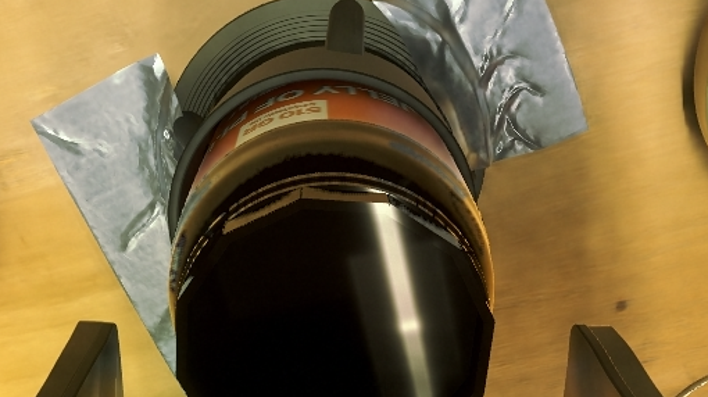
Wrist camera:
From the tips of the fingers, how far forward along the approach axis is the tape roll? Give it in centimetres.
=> 9.4
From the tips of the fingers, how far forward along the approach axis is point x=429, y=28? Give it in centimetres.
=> 11.1
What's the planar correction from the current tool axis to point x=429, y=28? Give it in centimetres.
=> 3.1 to the right / 4.9 up
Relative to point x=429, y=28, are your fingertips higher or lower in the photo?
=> lower
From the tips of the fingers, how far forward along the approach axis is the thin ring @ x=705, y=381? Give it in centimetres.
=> 11.3
